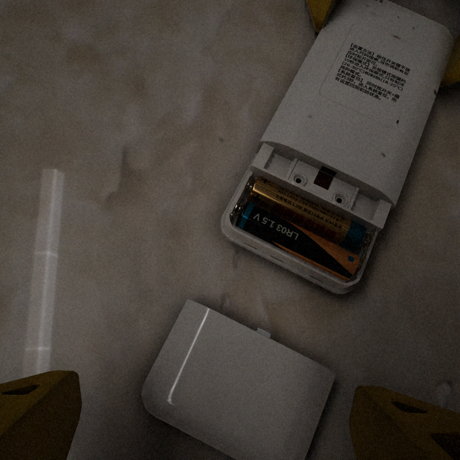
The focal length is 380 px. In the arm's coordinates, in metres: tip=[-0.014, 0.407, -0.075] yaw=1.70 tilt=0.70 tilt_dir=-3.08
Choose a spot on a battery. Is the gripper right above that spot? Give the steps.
Battery: at (325, 258)
Spot straight below the gripper: (213, 389)
Gap right in the image ≈ 0.035 m
Gap up in the image ≈ 0.042 m
Image right, in the arm's axes = (cos(yaw), sin(yaw)) = (cos(1.70), sin(1.70)) = (-0.129, 0.992)
Image up, in the arm's axes = (-sin(yaw), cos(yaw)) = (-0.992, -0.129)
Move = gap right · image right + gap up · image up = 0.035 · (-0.129, 0.992) + 0.042 · (-0.992, -0.129) = (-0.046, 0.029) m
New position = tip + move = (-0.014, 0.407) + (-0.046, 0.029) = (-0.060, 0.436) m
Length of the move = √((-0.046)² + 0.029²) = 0.054 m
Lined up (within 0.02 m)? 0.054 ≥ 0.02, so no
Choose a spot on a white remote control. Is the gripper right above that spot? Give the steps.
White remote control: at (351, 148)
Spot straight below the gripper: (213, 389)
Gap right in the image ≈ 0.044 m
Gap up in the image ≈ 0.082 m
Image right, in the arm's axes = (cos(yaw), sin(yaw)) = (cos(1.70), sin(1.70)) = (-0.129, 0.992)
Image up, in the arm's axes = (-sin(yaw), cos(yaw)) = (-0.992, -0.129)
Move = gap right · image right + gap up · image up = 0.044 · (-0.129, 0.992) + 0.082 · (-0.992, -0.129) = (-0.087, 0.033) m
New position = tip + move = (-0.014, 0.407) + (-0.087, 0.033) = (-0.101, 0.440) m
Length of the move = √((-0.087)² + 0.033²) = 0.093 m
Lined up (within 0.02 m)? 0.093 ≥ 0.02, so no
